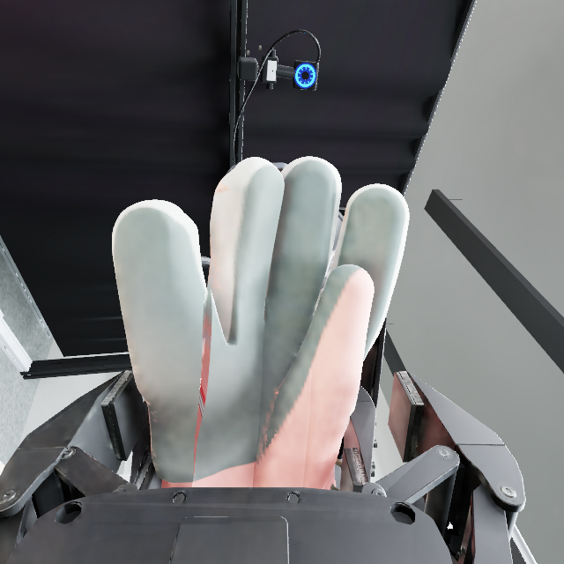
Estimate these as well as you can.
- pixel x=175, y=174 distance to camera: 1224 mm
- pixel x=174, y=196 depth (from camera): 1249 mm
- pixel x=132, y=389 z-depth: 142 mm
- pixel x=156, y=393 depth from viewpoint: 132 mm
